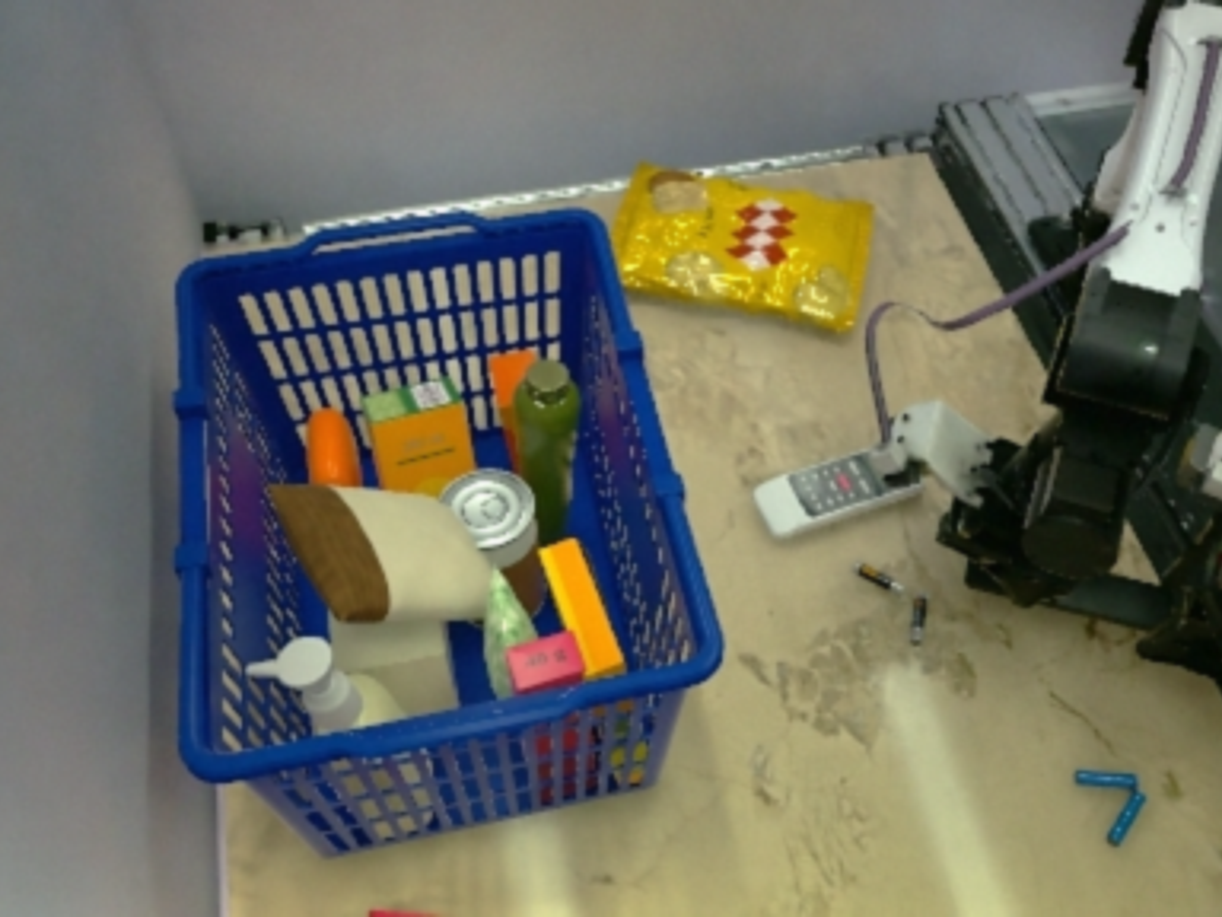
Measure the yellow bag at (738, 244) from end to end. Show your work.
Real span ≈ 23.4 cm
Endpoints: (614, 222), (865, 268)
Span in the image = √((865 − 614)² + (268 − 222)²) = 255 px
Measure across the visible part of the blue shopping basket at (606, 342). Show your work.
Real span ≈ 29.2 cm
Endpoints: (178, 576), (674, 467)
Span in the image = √((674 − 178)² + (576 − 467)²) = 508 px
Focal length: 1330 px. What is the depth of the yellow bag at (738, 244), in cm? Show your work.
Distance from the camera = focal length × real span / span in the image = 1330 × 23.4 / 255 = 122.0 cm
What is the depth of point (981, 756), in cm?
93.8
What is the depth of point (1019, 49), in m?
1.375
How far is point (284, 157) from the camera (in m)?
1.236
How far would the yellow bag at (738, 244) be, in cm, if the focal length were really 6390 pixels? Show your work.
Distance from the camera = focal length × real span / span in the image = 6390 × 23.4 / 255 = 586.4 cm
